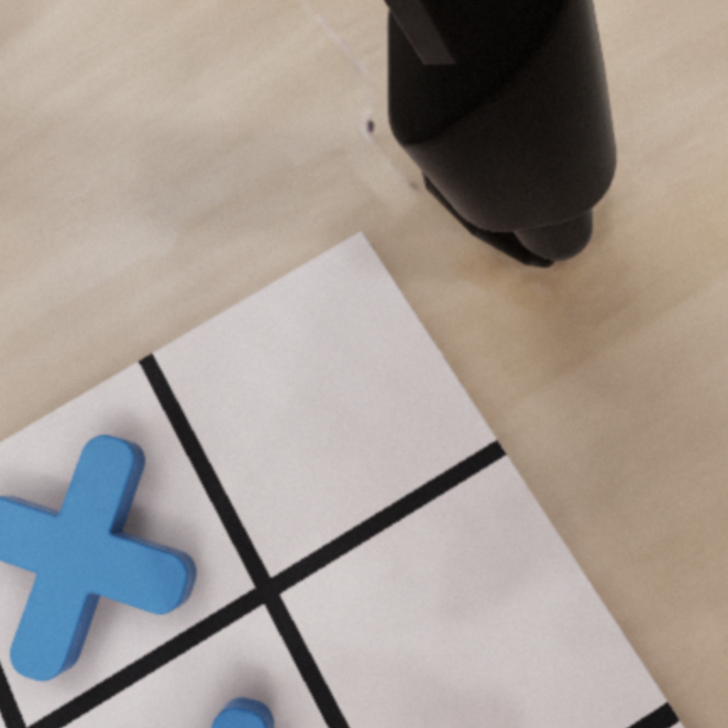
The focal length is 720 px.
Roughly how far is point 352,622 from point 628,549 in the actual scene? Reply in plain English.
It comes to 0.060 m.
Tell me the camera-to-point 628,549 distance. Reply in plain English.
Looks like 0.159 m.
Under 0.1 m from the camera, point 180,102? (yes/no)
No.
